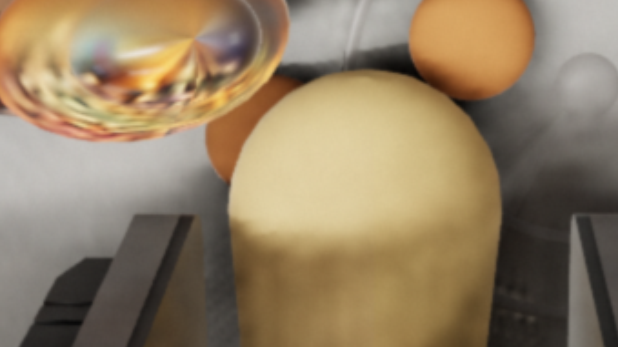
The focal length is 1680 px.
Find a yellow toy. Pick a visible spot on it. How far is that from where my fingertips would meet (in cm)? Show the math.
Where the fingertips would meet: at (384, 313), depth: about 18.4 cm
Yellow toy: at (373, 249), depth: about 17.4 cm
Forward = object depth - fingertip depth = 17.4 - 18.4 = -1.0 cm
Right of the fingertips: about -0.1 cm
Down from the fingertips: about -0.8 cm
Distance = sqrt(forward^2 + right^2 + down^2) = sqrt((-1.0)^2 + (-0.1)^2 + (-0.8)^2) = 1.3 cm
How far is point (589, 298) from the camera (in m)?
0.166
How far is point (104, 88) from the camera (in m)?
0.132
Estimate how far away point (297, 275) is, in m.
0.177
